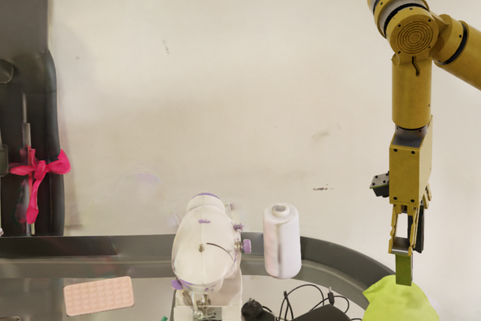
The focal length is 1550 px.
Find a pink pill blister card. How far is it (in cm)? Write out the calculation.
Pixel: (85, 302)
Opposite edges: (64, 301), (132, 291)
Apparent span = sqrt((132 - 64)^2 + (301 - 291)^2) = 69 px
Actual span ≈ 10.1 cm
Depth = focal length * actual span / apparent span = 1550 * 10.1 / 69 = 226.9 cm
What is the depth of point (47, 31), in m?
2.233
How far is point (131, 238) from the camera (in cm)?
238.7
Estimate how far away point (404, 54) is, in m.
1.922
